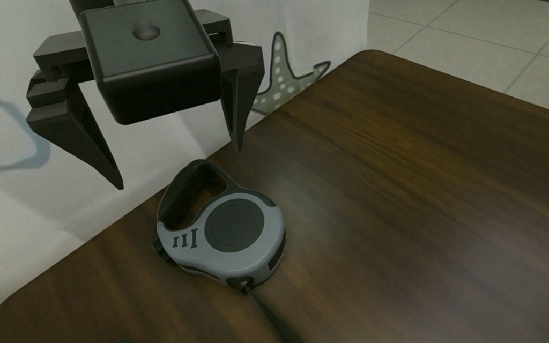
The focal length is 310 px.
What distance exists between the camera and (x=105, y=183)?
35.2cm

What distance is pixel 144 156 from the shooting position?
0.36 metres

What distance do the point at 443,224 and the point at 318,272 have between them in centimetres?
13.0

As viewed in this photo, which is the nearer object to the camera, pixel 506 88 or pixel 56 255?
pixel 56 255

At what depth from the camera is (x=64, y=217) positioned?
340 mm

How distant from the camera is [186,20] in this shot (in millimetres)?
115

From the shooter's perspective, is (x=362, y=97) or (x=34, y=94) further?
(x=362, y=97)

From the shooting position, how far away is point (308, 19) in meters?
0.40

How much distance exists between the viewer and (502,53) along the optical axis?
1.63 m

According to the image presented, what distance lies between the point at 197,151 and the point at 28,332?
0.25m

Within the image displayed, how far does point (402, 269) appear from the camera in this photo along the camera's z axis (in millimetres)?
275

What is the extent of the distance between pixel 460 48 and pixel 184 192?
1915 millimetres

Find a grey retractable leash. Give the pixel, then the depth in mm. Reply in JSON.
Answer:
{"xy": [237, 228], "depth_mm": 279}

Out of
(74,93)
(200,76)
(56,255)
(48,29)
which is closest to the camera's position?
(200,76)

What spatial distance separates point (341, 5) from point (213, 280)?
0.39 m

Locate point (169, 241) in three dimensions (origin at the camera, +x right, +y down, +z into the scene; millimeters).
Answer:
(-97, 65, 285)

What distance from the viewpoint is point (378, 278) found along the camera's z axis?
10.75 inches

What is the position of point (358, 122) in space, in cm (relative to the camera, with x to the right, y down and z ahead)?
(10.9, -6.3, 40.0)
